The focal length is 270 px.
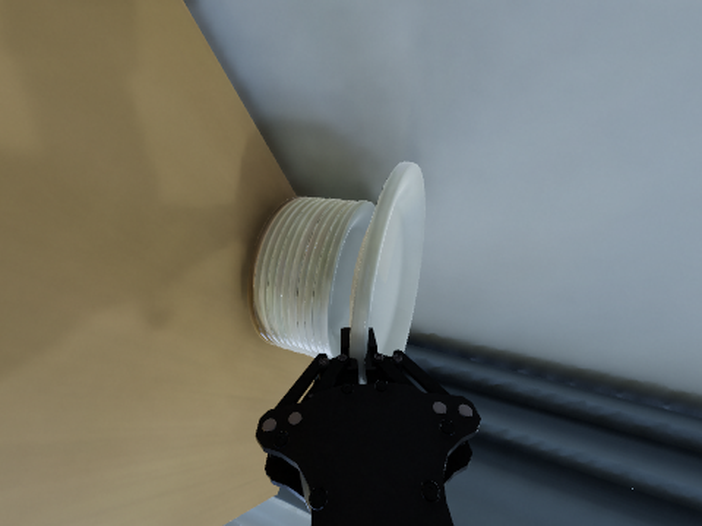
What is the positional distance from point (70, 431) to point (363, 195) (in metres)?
0.329

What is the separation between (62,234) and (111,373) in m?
0.099

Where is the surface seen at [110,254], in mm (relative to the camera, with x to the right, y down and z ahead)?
(-156, -5, 175)

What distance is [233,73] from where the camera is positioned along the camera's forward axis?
0.253 meters

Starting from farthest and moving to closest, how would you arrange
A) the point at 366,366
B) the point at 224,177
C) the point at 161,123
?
the point at 224,177 > the point at 161,123 > the point at 366,366

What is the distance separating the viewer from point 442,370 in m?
0.770

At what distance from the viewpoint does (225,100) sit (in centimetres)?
24.1

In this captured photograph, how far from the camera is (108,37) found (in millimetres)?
158

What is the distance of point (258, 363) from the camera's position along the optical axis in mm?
346

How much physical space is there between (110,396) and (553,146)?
0.391m

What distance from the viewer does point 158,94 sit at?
0.188 meters

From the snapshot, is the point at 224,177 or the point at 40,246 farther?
the point at 224,177

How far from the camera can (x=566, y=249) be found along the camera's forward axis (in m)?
0.337

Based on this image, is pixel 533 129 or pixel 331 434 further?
pixel 533 129

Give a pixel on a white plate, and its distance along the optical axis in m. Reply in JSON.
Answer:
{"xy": [394, 222], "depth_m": 0.231}

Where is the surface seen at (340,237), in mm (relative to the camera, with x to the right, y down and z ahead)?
(-10, -24, 257)

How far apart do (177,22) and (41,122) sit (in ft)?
0.387

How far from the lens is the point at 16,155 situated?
0.132 meters
